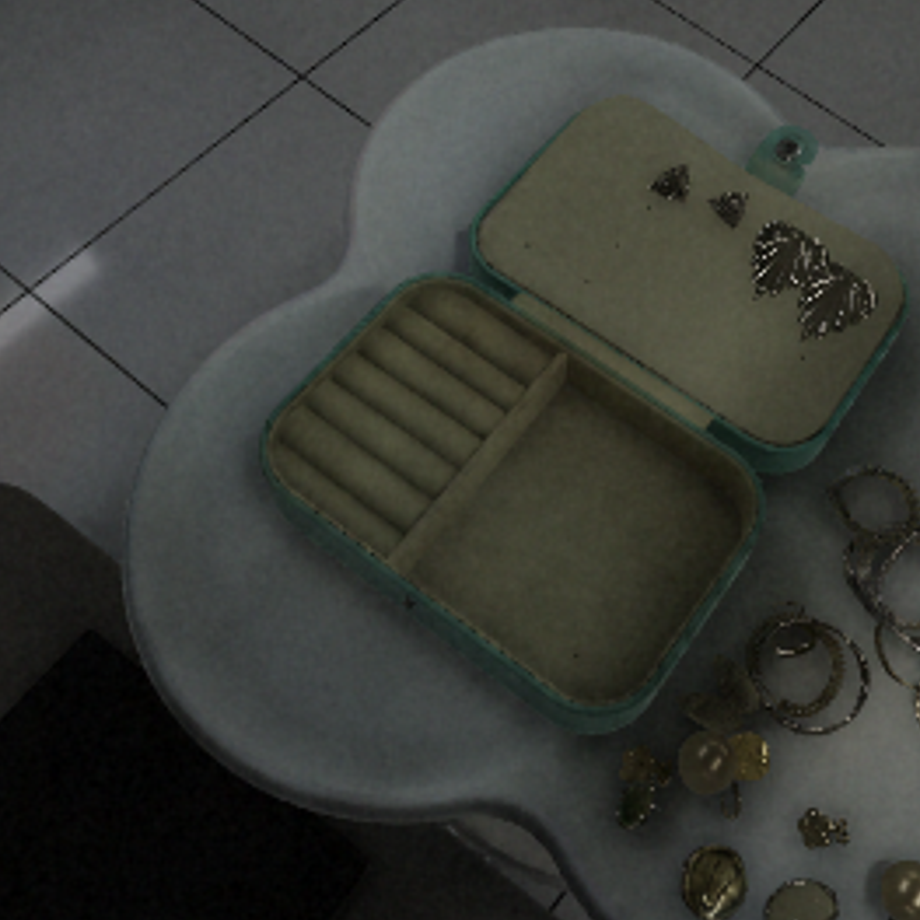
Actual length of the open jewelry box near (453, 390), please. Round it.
0.09m
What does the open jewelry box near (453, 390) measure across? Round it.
0.06m
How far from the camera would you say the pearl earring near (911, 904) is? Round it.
0.37m
